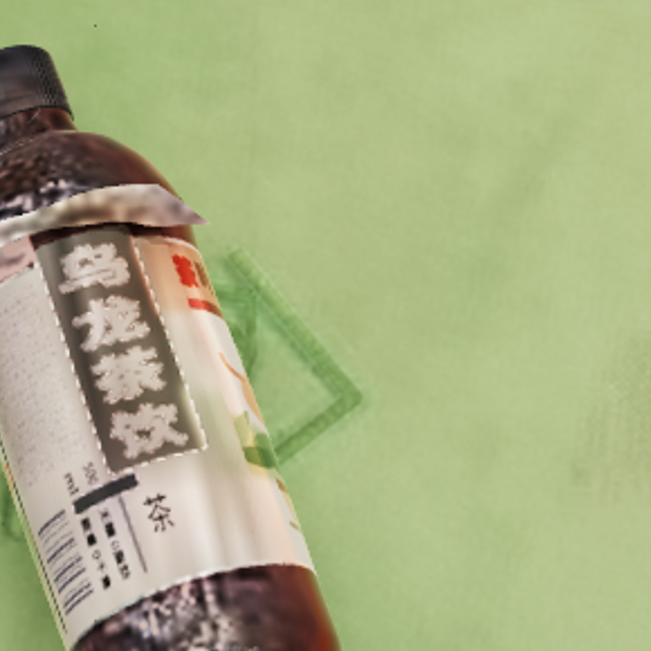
How far does the camera sit from pixel (384,223)? A rough figure will do. Tell me briefly.
Looks like 121 cm.
How far into the scene is the dark brown tea bottle at (178,528), counting from the camera? A rough figure will do. Answer in a sentence.
The camera is 111 cm from the dark brown tea bottle at (178,528).
Is it more than 50 cm from the camera to pixel (104,243)? True or false?
True
Can you estimate how far the dark brown tea bottle at (178,528) is from pixel (104,243)? A rough figure will do. Tell me briefly.
Just about 8 cm.
Could you tell me how far apart pixel (459,194) and pixel (640,319) really are? A rough figure will do. Answer in a sentence.
I get 6 cm.
I'm wondering how far pixel (503,506) is from pixel (371,19). A rough figure will do. Tell me briefly.
Best guess: 15 cm.
Tell me how far into the scene pixel (459,194) sits, measured from the camera. A rough figure will do. Tell me briefly.
Depth: 121 cm.
